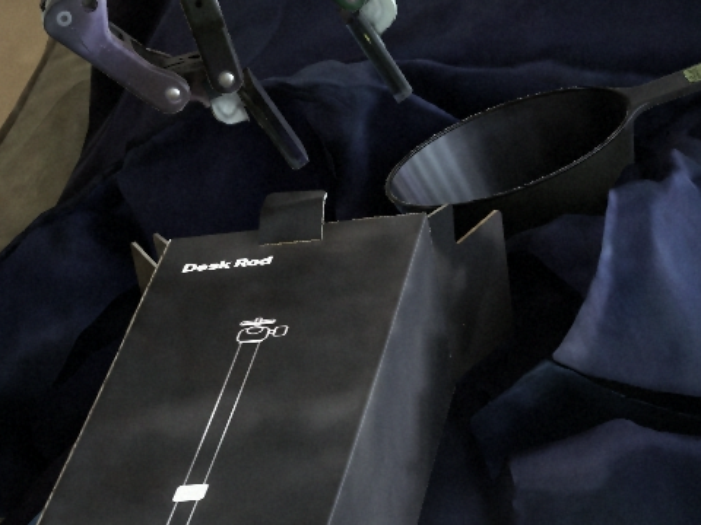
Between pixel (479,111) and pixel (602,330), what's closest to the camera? Pixel (602,330) is in front.
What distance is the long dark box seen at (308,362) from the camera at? The long dark box seen at (308,362) sits about 98 cm away.
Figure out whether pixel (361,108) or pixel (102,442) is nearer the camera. pixel (102,442)
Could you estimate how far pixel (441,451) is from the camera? About 108 cm.
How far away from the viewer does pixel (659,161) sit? Somewhere near 113 cm.
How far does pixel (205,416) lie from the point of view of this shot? About 96 cm from the camera.
